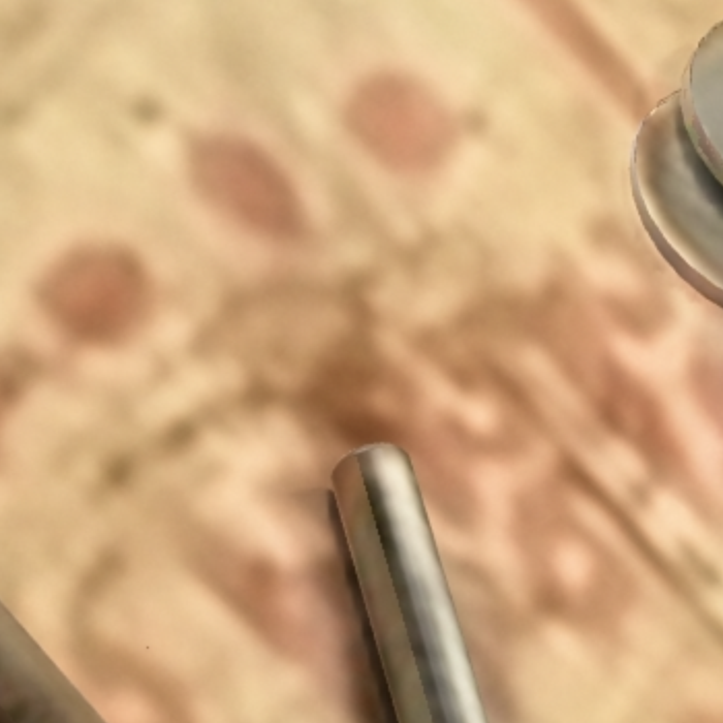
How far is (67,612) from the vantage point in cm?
31.4

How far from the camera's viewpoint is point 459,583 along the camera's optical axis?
0.332 m

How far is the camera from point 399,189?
1.167ft

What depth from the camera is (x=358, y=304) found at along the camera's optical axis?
346mm

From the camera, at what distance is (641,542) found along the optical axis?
0.343 meters

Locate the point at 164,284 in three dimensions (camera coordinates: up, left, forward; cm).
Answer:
(0.7, 1.7, 33.8)

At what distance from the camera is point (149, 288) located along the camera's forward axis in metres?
0.337

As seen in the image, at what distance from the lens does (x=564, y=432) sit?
34.7 centimetres

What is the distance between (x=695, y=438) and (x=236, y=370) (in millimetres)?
46

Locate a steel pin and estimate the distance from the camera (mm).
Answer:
(391, 567), 322 mm

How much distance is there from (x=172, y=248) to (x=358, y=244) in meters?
0.019

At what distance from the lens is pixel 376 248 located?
1.150 ft

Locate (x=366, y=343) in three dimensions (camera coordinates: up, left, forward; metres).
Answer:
(0.002, 0.000, 0.344)
